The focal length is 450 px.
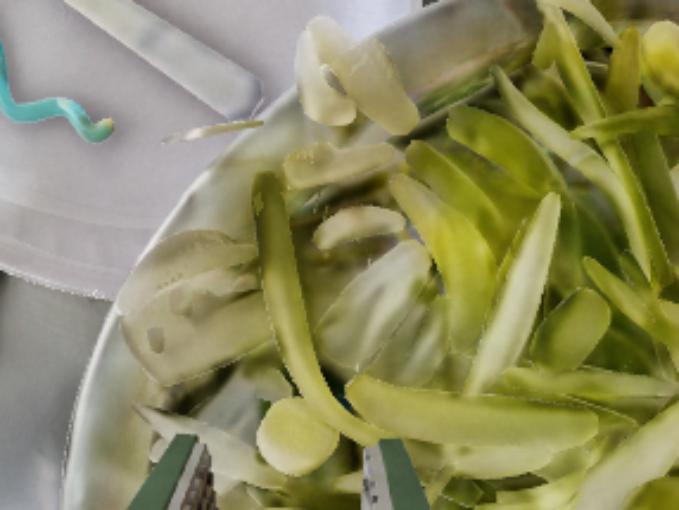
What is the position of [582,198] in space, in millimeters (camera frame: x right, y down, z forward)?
(61, -12, 102)

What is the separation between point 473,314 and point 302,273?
0.043 meters

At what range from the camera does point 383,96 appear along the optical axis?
3.75 inches

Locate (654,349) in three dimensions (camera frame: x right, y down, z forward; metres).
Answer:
(0.078, 0.027, 0.092)

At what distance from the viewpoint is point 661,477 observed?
0.237 feet

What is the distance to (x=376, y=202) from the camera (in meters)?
0.112

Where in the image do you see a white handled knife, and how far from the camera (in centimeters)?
(221, 96), 17.4 centimeters

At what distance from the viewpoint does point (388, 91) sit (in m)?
0.096

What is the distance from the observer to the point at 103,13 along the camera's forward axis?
0.524 feet

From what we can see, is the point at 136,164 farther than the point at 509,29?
Yes

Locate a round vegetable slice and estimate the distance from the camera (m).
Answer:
(288, 430), 0.098 m

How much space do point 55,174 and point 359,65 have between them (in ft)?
0.554

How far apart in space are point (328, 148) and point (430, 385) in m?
0.063

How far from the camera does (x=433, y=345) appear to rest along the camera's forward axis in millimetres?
107

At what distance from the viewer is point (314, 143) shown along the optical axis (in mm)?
98

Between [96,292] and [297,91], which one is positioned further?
[96,292]

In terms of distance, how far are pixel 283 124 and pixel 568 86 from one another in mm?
69

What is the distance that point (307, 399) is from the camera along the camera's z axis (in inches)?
4.02

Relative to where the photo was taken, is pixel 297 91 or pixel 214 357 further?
pixel 214 357
